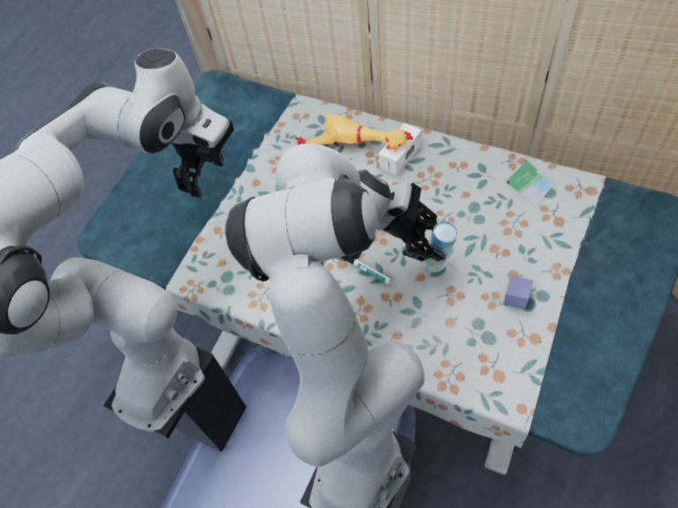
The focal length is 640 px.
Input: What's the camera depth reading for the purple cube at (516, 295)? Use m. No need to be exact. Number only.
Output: 1.5
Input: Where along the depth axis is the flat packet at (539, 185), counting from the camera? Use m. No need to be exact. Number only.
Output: 1.7
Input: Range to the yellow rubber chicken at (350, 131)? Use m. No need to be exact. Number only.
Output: 1.7
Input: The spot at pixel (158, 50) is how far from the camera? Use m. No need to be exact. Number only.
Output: 1.1
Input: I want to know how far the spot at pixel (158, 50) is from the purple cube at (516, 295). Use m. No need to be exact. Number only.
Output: 0.9
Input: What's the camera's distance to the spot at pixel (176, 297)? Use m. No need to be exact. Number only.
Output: 1.6
